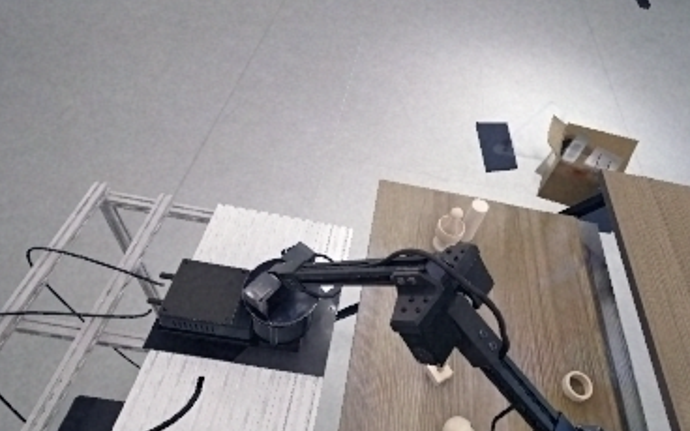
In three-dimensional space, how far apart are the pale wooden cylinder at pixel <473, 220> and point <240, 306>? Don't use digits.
three hundred ninety-four millimetres
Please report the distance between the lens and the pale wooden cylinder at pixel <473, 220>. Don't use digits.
seven hundred forty-three millimetres
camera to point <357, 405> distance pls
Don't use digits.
six hundred seven millimetres
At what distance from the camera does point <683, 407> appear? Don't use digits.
four hundred ninety-six millimetres
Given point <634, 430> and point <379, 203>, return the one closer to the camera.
point <634, 430>
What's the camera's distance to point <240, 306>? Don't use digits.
six hundred twenty-one millimetres
